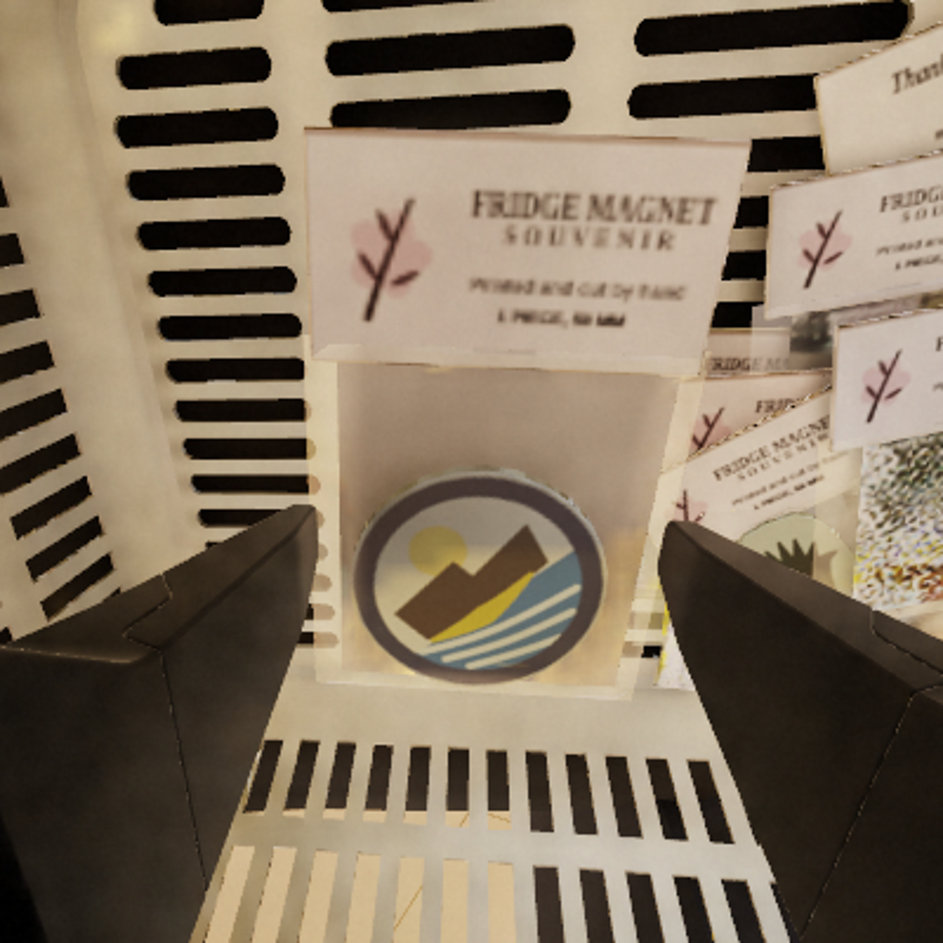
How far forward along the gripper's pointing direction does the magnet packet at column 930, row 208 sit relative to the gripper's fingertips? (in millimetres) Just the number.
69
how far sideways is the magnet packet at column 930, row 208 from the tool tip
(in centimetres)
right by 10.6
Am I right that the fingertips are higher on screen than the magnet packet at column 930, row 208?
no
